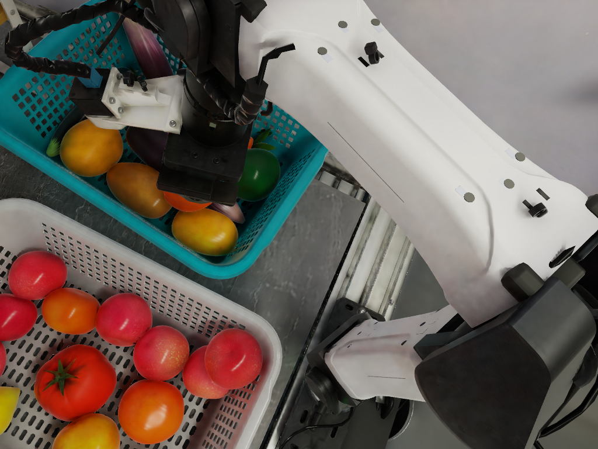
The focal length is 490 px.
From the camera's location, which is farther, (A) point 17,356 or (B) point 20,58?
(A) point 17,356

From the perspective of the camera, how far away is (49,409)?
50.3 cm

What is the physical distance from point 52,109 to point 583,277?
616 millimetres

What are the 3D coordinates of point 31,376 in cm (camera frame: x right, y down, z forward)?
(-30.1, 17.1, 55.1)

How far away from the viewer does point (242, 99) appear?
241 mm

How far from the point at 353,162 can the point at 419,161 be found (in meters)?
0.043

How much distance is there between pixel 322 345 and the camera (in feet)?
1.603

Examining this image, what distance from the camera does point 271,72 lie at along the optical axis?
24.5 cm

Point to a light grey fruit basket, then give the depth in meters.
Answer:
[26, 232], 0.544 meters

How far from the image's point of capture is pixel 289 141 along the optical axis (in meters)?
0.683

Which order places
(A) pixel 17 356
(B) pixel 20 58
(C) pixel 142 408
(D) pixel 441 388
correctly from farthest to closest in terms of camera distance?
(A) pixel 17 356
(C) pixel 142 408
(B) pixel 20 58
(D) pixel 441 388

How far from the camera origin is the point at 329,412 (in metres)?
0.587

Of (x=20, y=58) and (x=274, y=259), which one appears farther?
(x=274, y=259)

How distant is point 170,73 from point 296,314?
0.369 m

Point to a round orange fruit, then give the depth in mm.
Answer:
(155, 421), 508 mm

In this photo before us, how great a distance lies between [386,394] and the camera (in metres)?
0.402

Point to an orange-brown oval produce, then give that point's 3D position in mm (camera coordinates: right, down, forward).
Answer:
[128, 176], at (-207, -58, 595)

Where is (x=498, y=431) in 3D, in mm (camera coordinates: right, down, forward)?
(92, 95, 225)

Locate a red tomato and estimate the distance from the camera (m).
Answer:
(55, 390), 0.500 m

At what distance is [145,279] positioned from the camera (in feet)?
1.741

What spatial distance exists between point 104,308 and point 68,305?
0.038m

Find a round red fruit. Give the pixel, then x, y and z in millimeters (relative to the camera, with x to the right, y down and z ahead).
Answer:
(230,352), at (-69, 130, 498)
